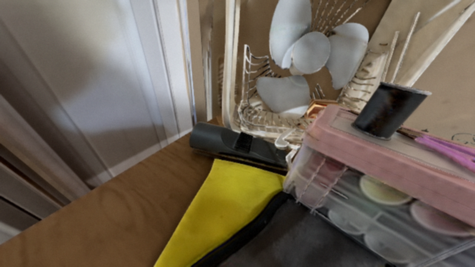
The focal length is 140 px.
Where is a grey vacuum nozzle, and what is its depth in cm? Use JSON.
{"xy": [208, 139], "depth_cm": 16.2}
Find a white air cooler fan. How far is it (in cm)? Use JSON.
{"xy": [289, 108], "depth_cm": 21.1}
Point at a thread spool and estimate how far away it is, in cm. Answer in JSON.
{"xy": [377, 117], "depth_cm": 9.2}
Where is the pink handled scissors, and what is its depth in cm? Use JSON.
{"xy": [442, 147], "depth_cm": 9.0}
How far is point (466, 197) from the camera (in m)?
0.07
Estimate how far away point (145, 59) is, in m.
0.23
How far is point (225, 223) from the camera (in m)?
0.11
